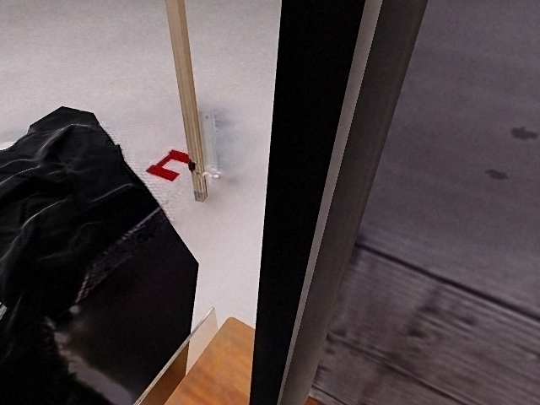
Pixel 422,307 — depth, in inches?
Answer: It's roughly 3.8in from the lens.
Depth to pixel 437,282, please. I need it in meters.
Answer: Estimated at 0.088m.
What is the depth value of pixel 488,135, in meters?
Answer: Around 0.062m.
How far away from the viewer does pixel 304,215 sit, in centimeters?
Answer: About 3.6cm from the camera.
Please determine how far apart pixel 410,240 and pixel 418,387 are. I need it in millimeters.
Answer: Around 67mm.
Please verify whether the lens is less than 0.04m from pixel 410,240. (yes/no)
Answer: no
